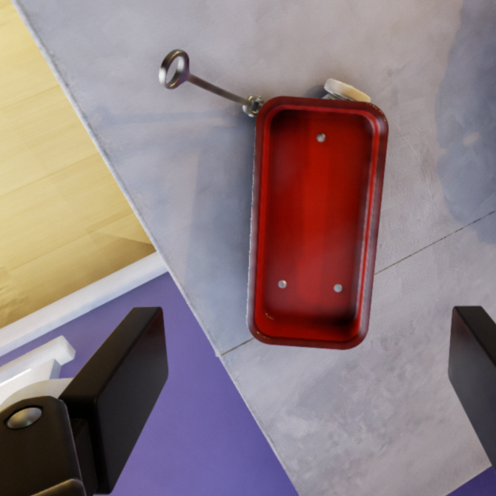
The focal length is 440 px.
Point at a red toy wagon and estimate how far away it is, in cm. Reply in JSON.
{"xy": [295, 293], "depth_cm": 19.5}
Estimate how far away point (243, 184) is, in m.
0.202
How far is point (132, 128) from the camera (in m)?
0.178
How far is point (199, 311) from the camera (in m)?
0.217
